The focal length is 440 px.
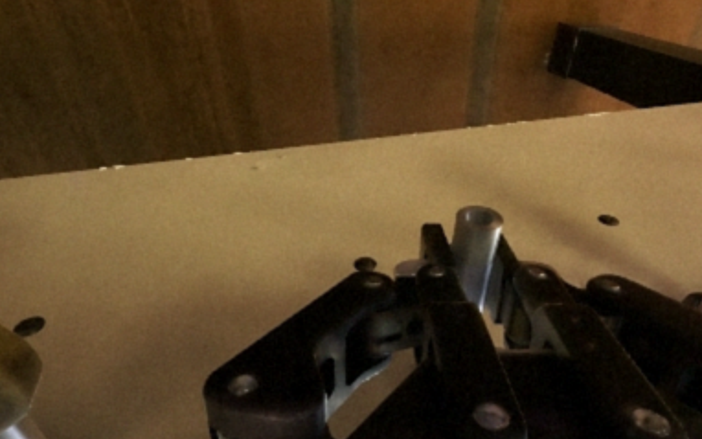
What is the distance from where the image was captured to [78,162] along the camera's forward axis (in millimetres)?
900

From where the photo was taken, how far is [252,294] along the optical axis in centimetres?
23.2

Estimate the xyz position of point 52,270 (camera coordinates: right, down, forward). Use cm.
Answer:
(-16.4, 3.0, 25.1)

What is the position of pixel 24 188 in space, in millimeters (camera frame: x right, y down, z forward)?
(-233, -20, 330)

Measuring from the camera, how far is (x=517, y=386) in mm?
85

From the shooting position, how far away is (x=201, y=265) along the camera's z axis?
0.832ft

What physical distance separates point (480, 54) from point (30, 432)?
1.037m

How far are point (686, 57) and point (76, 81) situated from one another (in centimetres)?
106.3

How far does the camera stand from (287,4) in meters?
0.847

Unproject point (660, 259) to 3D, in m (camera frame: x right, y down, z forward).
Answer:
(0.183, 0.025, 0.252)

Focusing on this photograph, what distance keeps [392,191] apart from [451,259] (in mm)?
188

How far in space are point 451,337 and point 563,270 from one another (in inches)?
7.25

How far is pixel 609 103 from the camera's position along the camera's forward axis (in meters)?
1.162

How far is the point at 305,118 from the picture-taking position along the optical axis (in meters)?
0.971

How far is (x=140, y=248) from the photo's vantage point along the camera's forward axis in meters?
0.267

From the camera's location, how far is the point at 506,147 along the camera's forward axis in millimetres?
385

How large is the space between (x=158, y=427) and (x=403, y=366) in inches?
3.98

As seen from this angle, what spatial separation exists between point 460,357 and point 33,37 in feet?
3.088
